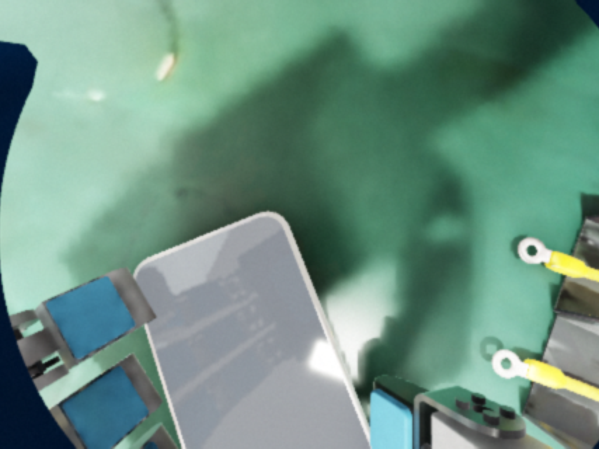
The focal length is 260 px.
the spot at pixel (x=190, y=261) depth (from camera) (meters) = 0.12
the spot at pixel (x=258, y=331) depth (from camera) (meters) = 0.11
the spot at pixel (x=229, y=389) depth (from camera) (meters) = 0.11
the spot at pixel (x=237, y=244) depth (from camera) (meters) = 0.12
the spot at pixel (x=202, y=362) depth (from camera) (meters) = 0.11
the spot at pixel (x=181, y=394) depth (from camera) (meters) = 0.11
